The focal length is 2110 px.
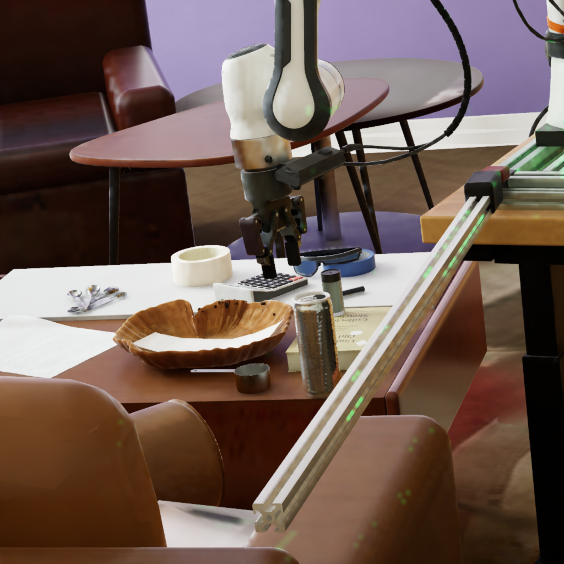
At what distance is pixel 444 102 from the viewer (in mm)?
4983

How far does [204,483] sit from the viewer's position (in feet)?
8.513

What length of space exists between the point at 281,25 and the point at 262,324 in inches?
22.56

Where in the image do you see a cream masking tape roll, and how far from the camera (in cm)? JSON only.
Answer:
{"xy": [202, 266], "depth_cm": 370.0}

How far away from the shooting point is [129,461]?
6.576ft

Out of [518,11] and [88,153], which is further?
[88,153]

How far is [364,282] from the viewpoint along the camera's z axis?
3.619 m

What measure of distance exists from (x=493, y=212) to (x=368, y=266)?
2.774 feet

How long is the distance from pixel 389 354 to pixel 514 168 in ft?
2.420

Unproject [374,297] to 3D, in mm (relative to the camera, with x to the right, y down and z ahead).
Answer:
(155, 25, 3534)

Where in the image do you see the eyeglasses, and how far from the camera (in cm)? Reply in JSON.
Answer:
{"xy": [312, 257], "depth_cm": 366.1}

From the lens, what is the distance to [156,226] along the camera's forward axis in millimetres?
5111

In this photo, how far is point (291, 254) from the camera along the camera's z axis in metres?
3.277

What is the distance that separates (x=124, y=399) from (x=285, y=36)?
2.007 feet

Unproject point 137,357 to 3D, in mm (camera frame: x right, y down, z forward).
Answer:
(-225, 118, 3295)

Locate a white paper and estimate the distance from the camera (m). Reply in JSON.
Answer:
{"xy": [64, 348], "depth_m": 3.494}

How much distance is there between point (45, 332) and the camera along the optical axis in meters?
3.587

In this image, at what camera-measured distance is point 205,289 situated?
3.695m

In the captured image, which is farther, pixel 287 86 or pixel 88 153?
pixel 88 153

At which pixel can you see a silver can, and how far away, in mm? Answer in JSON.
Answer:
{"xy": [318, 316], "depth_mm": 3075}

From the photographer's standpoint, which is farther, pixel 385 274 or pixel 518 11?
pixel 385 274
